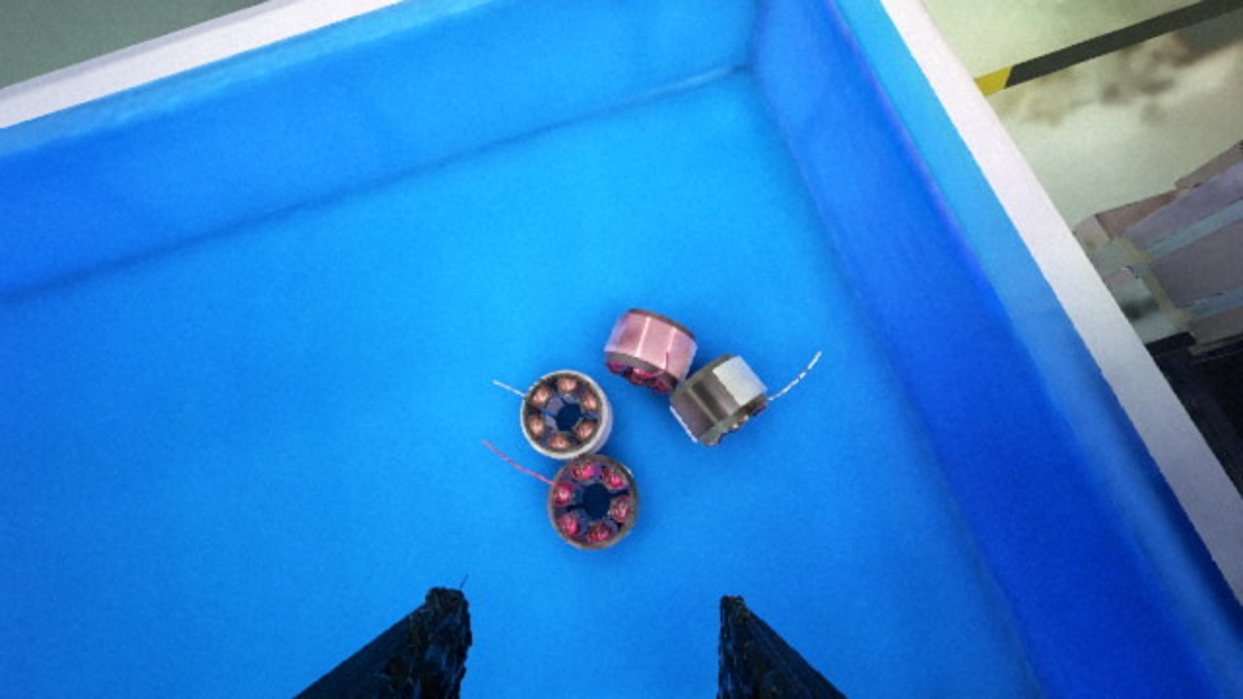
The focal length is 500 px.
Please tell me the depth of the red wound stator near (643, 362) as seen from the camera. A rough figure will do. 8 inches
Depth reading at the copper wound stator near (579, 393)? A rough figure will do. 8 inches
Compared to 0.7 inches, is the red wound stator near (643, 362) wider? yes
